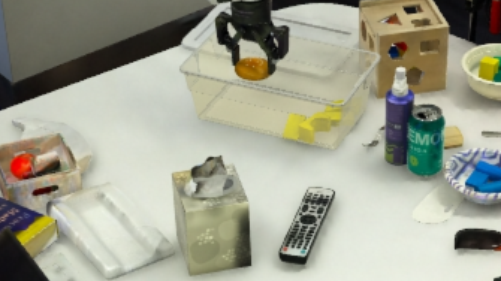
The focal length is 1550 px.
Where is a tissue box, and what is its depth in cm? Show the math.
Location: (211, 224)
Opposite edges: (203, 163), (221, 270)
Span in the image = √((221 - 203)² + (270 - 163)²) = 109 px
True span ≈ 18.0 cm
Distance from the camera = focal length · true span / span in the image = 1550 · 18.0 / 109 = 256.0 cm
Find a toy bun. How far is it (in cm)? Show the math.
Location: (256, 73)
Opposite edges: (234, 68), (267, 68)
Span in the image = 267 - 234 = 33 px
True span ≈ 6.1 cm
Distance from the camera = focal length · true span / span in the image = 1550 · 6.1 / 33 = 286.5 cm
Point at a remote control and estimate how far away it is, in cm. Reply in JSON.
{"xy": [299, 238], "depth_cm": 258.8}
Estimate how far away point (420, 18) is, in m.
2.961
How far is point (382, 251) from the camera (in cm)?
259.6
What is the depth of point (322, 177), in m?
2.773
